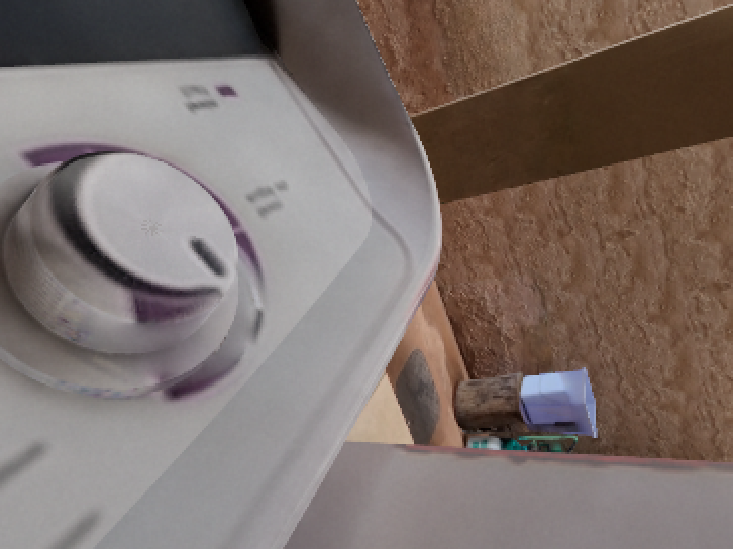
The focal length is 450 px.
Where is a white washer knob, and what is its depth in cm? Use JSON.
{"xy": [43, 271], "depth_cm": 8.5}
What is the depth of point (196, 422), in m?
0.11
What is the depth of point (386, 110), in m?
0.22
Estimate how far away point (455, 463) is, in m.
0.21
